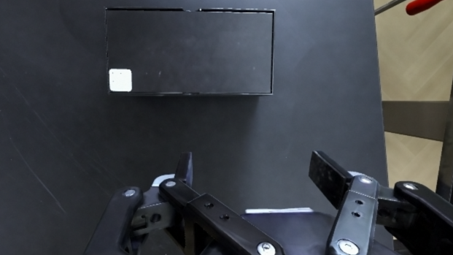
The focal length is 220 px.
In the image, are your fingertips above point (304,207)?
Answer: Yep.
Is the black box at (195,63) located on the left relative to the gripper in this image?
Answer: yep
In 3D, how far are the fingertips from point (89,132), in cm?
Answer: It measures 27.9 centimeters.
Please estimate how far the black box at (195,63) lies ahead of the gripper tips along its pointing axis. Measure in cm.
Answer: The black box at (195,63): 11.6 centimeters.
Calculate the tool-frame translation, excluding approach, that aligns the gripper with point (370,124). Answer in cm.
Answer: Move the gripper 23.1 centimeters right and 3.4 centimeters down.
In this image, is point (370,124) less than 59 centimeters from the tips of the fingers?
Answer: yep
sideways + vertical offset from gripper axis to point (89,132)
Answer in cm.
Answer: Shift 21.7 centimeters left and 4.2 centimeters down.
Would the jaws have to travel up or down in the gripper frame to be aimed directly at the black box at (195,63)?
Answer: It's up.
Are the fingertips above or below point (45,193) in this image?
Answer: The fingertips appear above point (45,193) in the image.
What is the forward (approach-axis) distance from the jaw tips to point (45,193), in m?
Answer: Roughly 0.151 meters ahead of the tips.
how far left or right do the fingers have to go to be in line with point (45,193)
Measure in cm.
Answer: Probably 29.2 centimeters left.
